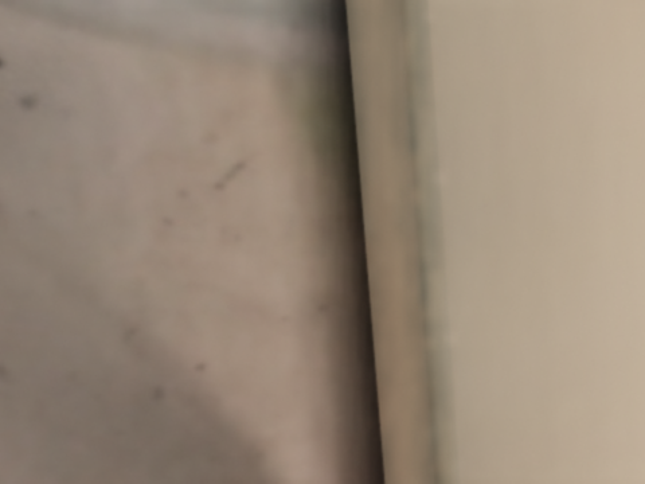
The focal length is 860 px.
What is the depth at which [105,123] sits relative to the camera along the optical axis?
9.7cm

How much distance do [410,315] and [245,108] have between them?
31 millimetres

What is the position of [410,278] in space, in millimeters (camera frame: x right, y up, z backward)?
(9, -4, -88)

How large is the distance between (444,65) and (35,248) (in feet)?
0.162

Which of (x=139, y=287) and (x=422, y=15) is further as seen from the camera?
(x=139, y=287)

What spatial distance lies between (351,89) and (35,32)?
3.6 centimetres

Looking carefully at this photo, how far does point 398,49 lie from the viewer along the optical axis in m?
0.083

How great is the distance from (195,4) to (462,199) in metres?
0.039

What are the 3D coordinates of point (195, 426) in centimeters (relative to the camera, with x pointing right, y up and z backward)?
(-1.5, -2.2, -10.4)

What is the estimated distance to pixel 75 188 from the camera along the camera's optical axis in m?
0.097

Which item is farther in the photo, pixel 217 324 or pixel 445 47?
pixel 217 324

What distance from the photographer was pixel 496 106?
3.25 inches

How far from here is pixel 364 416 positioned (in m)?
0.109

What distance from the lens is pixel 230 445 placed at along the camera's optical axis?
10.5 centimetres

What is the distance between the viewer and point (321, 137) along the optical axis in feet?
0.338

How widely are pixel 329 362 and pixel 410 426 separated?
0.055ft

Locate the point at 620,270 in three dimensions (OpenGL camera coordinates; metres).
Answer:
(0.031, -0.003, -0.089)

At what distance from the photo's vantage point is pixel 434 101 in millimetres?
81

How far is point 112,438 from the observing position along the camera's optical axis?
0.101 m

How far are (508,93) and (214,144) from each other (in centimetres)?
3.5

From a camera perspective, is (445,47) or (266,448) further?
(266,448)
